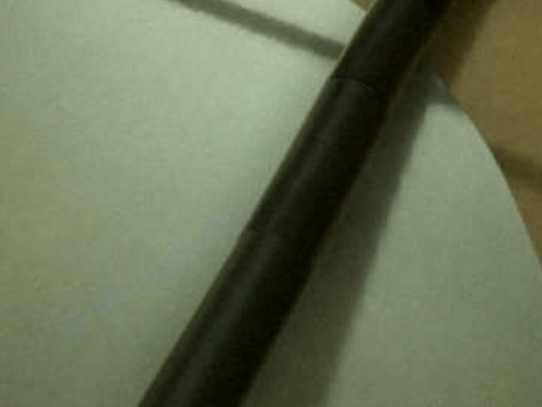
Q: Where along the depth axis is the spot at pixel column 331, row 84, counting from the camera (centimetres)? Round it.
A: About 18 centimetres.
Q: Check whether the distance from the camera to the spot at pixel column 234, row 178 is below 12 centimetres.
A: No
Q: How far back from the lens is the spot at pixel column 87, row 193 (centimetres)? Round it.
A: Close to 19 centimetres.
Q: How far into the scene is the spot at pixel column 237, row 220, counting from the camera (centimetres)? Round it.
A: It's about 19 centimetres away.
Q: How far is the spot at pixel column 220, row 207 from me, looking through this camera (centimetres)? Round it.
A: I'd estimate 19 centimetres.
Q: What is the depth value of the spot at pixel column 90, row 204 (centimetres)? Round it.
A: That's 19 centimetres.
